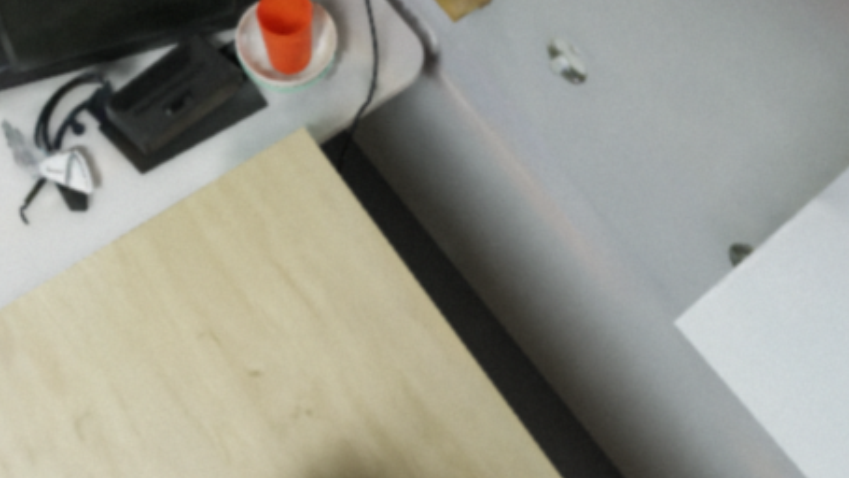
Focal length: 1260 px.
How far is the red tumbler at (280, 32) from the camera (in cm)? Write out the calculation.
Physical size ≈ 7.2 cm
Edges: (263, 37), (311, 24)
Apparent size = sqrt((311 - 263)^2 + (37 - 24)^2) = 50 px
Distance = focal length * physical size / apparent size = 1260 * 7.2 / 50 = 181.4 cm
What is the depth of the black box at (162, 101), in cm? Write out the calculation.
Physical size ≈ 18.6 cm
Edges: (123, 132), (223, 55)
Apparent size = sqrt((223 - 123)^2 + (132 - 55)^2) = 126 px
Distance = focal length * physical size / apparent size = 1260 * 18.6 / 126 = 186.0 cm
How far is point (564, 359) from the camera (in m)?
2.373
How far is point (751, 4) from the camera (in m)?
1.318
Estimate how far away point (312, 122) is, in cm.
191.2
